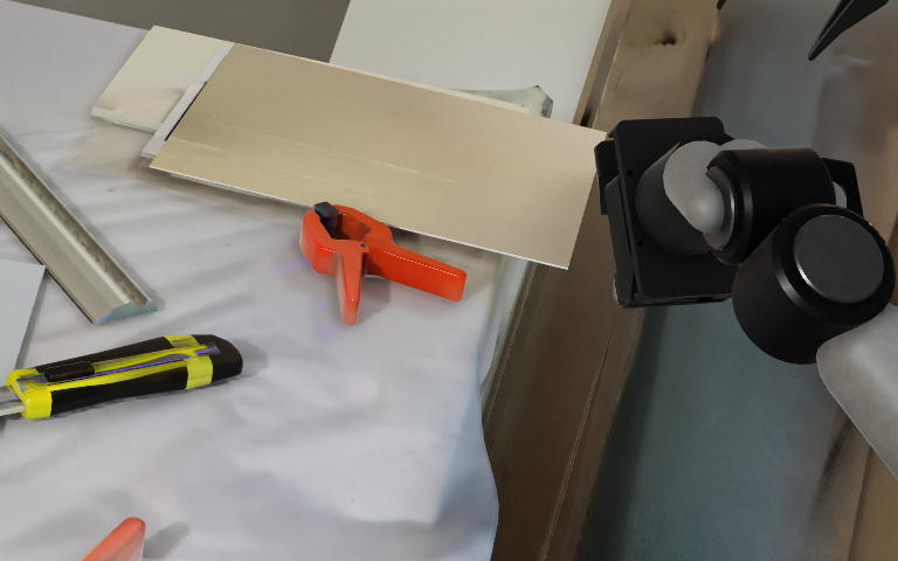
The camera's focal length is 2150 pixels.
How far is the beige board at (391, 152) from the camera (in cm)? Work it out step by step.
Physical span ≈ 28.6 cm
Endpoints: (191, 104), (586, 200)
Apparent span = √((586 - 191)² + (200 - 104)²) = 406 px
Depth = focal length · physical span / apparent span = 2150 · 28.6 / 406 = 151.5 cm
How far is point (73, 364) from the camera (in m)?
1.198
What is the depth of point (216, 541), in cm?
112.8
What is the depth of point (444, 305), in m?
1.367
